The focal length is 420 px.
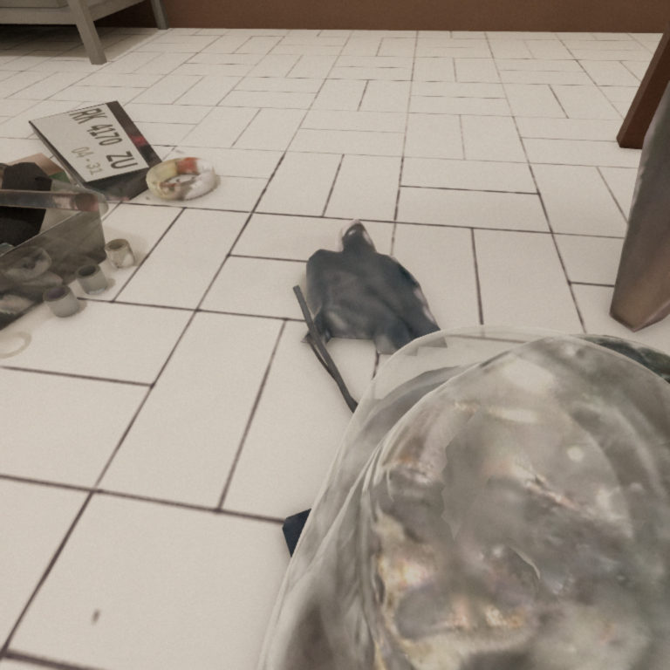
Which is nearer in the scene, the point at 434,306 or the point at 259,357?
the point at 259,357

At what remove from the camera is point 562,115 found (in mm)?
803

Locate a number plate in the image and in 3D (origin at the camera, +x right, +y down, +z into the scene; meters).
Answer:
(105, 154), at (-0.368, -0.289, 0.674)

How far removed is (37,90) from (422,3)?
1076mm

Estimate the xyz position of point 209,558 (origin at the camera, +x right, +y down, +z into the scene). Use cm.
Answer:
(-8.5, 15.1, 28.3)

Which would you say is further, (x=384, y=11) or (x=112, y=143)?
(x=384, y=11)

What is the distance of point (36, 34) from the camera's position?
4.520ft

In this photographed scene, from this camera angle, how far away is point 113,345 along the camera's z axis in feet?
1.374

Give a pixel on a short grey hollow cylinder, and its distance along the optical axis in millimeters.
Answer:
[59, 302], 433 millimeters

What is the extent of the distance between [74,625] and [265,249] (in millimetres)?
399

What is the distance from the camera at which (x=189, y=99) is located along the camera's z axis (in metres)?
0.914

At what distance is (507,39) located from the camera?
1.199m

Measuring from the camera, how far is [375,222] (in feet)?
1.847

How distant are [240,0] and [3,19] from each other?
25.56 inches

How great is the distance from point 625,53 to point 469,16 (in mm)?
449

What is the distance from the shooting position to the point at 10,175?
501 mm

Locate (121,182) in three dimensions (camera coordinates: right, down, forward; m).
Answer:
(-0.311, -0.222, 0.612)

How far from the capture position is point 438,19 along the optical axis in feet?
4.162

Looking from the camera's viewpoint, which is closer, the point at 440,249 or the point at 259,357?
the point at 259,357
